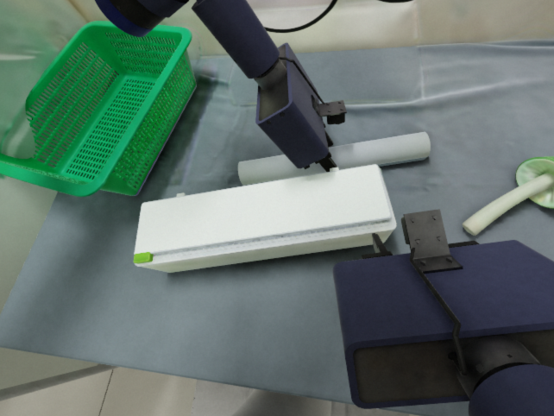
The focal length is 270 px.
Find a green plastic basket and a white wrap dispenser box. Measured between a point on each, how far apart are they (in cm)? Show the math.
Green plastic basket: pixel (105, 145), depth ≈ 53.8 cm
White wrap dispenser box: pixel (244, 234), depth ≈ 33.7 cm
Difference across the image ≈ 35.3 cm
Depth difference = 53.8 − 33.7 = 20.1 cm
Distance = √(difference across the image² + depth difference²) = √(35.3² + 20.1²) = 40.6 cm
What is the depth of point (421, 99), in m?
0.47
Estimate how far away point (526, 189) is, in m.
0.35
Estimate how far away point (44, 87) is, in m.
0.49
